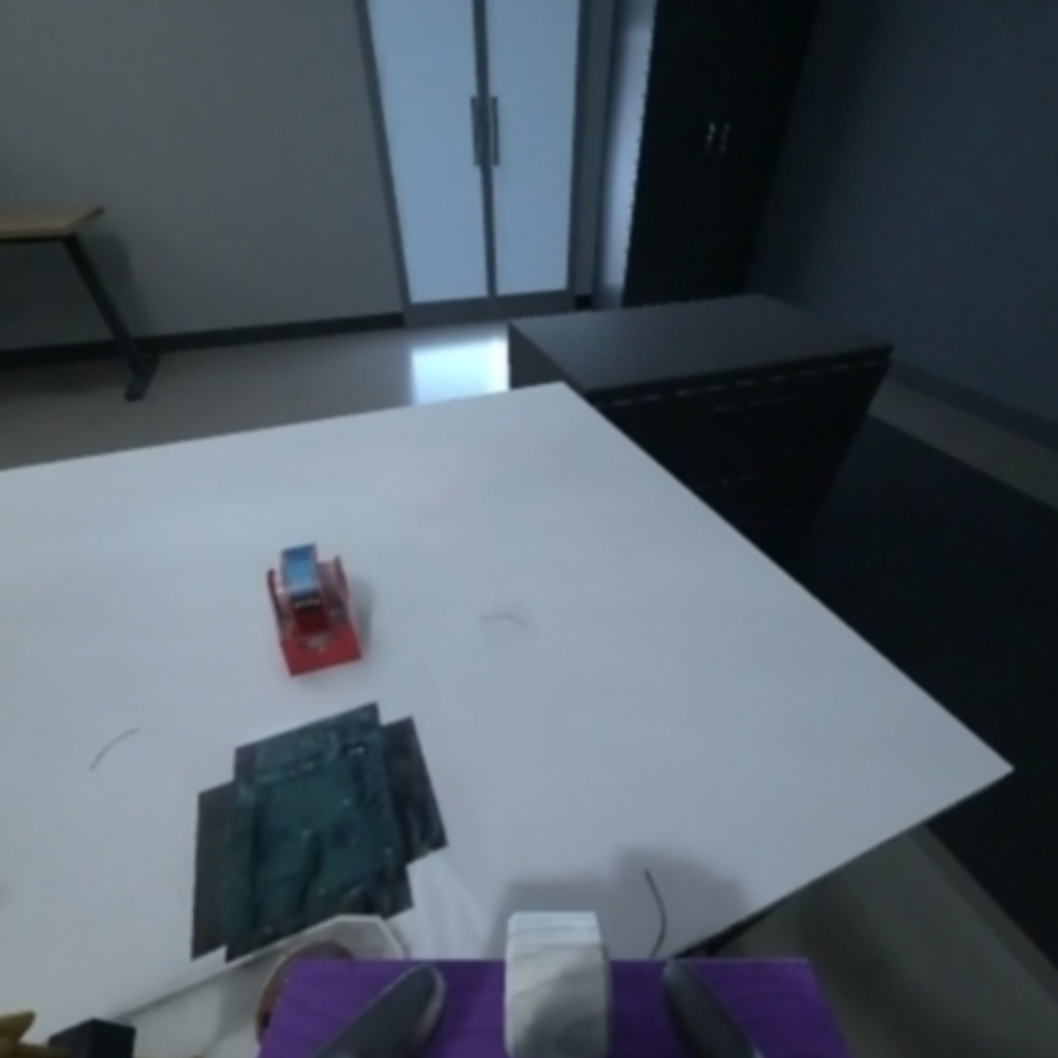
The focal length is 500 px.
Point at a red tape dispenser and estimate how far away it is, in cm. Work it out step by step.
Pixel: (296, 581)
Edges: (297, 547), (327, 668)
Size in pixels = √((327 - 297)² + (668 - 547)²) = 125 px
Real size ≈ 10.5 cm
Depth = focal length × real size / size in pixels = 500 × 10.5 / 125 = 42.0 cm
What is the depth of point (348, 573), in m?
0.513
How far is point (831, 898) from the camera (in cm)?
96.2
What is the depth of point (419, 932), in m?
0.290
